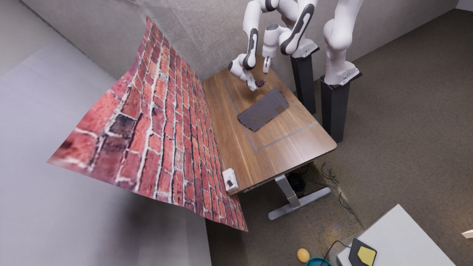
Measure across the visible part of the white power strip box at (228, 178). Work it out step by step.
Physical span ≈ 14.8 cm
Opposite edges: (226, 169), (232, 190)
Span in the image = √((232 − 226)² + (190 − 169)²) = 22 px
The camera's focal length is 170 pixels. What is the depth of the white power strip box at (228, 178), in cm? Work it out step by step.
Distance from the camera = focal length × physical span ÷ span in the image = 170 × 14.8 ÷ 22 = 114.4 cm
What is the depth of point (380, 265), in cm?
103.3
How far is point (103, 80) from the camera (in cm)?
165.4
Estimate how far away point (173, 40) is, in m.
1.69
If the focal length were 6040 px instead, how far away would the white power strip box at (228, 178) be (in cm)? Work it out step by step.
Distance from the camera = focal length × physical span ÷ span in the image = 6040 × 14.8 ÷ 22 = 4063.3 cm
